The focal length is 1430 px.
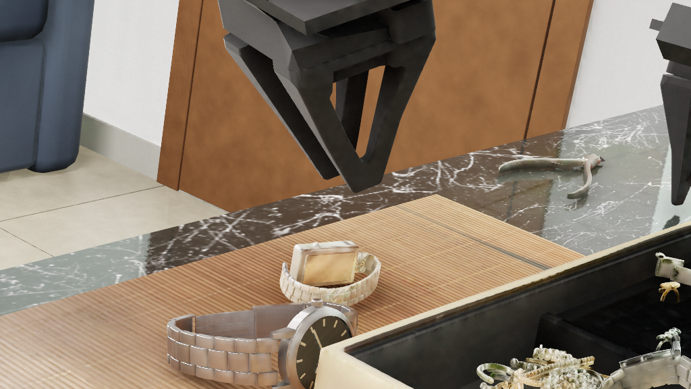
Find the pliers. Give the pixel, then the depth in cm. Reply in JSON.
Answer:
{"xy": [590, 162], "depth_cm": 89.1}

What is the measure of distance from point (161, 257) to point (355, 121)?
10.9cm

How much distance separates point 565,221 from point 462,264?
4.50 inches

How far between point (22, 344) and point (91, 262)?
0.308ft

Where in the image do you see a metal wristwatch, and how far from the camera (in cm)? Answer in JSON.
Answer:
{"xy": [295, 326], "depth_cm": 52.7}

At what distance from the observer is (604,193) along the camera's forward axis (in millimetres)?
855

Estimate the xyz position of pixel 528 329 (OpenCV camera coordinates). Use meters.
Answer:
(0.075, 0.055, 0.586)

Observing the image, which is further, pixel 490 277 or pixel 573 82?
pixel 573 82

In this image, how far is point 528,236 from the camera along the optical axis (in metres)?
0.754

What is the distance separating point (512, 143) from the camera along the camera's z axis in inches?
36.37

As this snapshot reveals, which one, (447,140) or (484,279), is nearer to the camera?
(484,279)

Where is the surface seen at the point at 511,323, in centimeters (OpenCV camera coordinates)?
(6.6, 5.2, 57.3)

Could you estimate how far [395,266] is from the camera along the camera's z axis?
2.243 ft

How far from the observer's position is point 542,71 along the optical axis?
2341mm

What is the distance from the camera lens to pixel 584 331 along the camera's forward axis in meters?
0.581

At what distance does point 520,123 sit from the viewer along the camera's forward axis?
2.383 meters

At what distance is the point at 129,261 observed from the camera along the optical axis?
64.3 cm

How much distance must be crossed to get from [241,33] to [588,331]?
0.622ft

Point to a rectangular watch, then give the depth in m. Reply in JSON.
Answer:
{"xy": [306, 262], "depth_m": 0.632}

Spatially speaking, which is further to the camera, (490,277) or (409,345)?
(490,277)
